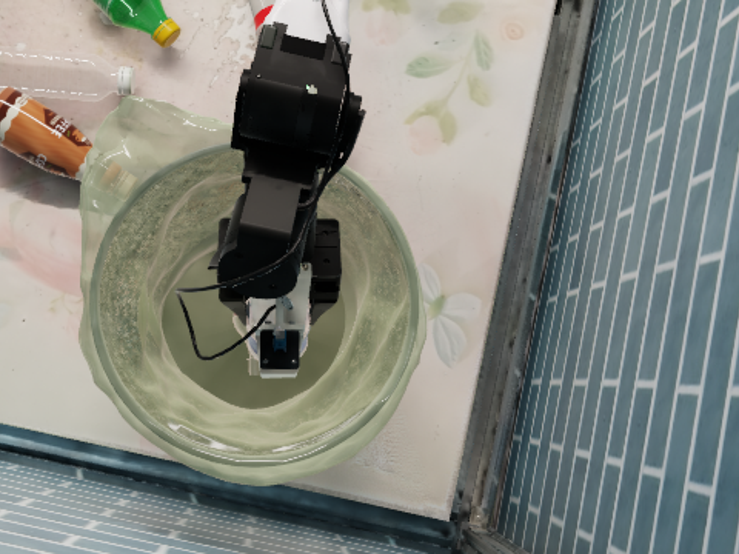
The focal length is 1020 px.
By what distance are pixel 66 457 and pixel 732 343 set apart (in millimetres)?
713

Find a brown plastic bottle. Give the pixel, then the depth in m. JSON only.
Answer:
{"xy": [31, 143], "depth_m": 1.038}

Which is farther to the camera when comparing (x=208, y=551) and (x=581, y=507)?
(x=581, y=507)

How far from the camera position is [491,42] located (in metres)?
1.15

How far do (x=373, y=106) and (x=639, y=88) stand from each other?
0.31 m

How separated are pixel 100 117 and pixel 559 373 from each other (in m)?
0.56

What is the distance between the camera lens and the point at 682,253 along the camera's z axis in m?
0.76

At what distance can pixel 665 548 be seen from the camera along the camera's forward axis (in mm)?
676

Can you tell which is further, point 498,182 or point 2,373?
point 498,182

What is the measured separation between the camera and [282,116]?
0.70 m

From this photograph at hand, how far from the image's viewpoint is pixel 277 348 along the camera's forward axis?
0.78 meters

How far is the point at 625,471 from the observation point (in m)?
0.78

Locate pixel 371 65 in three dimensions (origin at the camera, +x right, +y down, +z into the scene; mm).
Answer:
(3, -236, 1139)

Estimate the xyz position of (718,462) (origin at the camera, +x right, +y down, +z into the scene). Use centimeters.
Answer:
(21.3, 11.3, 62.6)

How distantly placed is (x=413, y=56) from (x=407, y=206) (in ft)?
0.56

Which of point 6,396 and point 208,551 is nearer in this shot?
point 208,551

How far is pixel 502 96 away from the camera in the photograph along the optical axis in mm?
1149

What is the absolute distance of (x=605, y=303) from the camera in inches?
35.83
